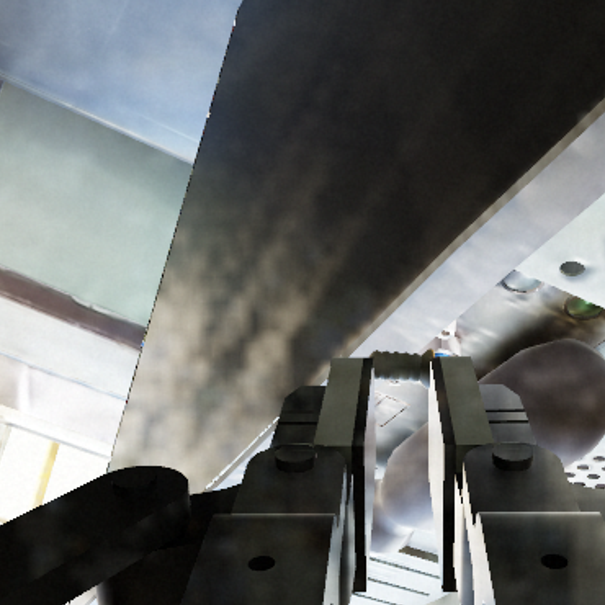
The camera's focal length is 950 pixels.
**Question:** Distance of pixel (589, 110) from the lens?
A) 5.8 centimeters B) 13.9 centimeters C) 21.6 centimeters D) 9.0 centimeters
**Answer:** B) 13.9 centimeters

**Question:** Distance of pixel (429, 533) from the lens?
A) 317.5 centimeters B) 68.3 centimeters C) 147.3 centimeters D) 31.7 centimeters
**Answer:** D) 31.7 centimeters

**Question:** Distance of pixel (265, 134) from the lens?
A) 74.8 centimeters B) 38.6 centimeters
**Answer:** B) 38.6 centimeters

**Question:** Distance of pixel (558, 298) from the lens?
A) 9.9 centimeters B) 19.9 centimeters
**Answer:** B) 19.9 centimeters

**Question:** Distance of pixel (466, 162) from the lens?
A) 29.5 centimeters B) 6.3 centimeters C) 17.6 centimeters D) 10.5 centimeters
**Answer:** C) 17.6 centimeters

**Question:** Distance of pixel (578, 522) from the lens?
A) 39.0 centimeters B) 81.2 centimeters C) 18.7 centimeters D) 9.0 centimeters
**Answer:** D) 9.0 centimeters

